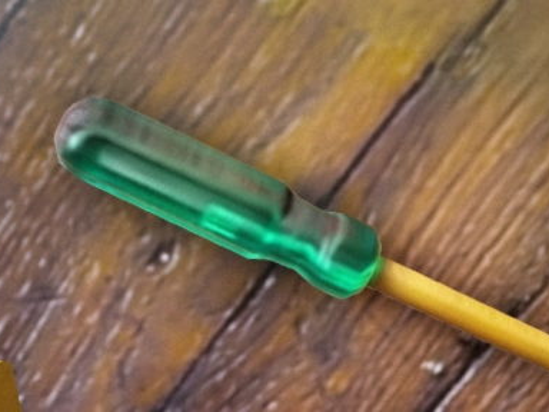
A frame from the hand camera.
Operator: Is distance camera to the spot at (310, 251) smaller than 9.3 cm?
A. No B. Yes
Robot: A
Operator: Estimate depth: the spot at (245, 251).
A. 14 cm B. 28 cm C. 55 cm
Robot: A
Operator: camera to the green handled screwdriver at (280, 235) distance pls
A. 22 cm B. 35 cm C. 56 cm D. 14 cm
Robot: D
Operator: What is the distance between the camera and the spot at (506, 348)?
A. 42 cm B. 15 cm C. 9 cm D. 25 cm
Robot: B
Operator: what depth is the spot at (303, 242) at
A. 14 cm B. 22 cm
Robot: A
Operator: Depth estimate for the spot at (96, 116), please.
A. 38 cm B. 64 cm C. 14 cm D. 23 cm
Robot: C
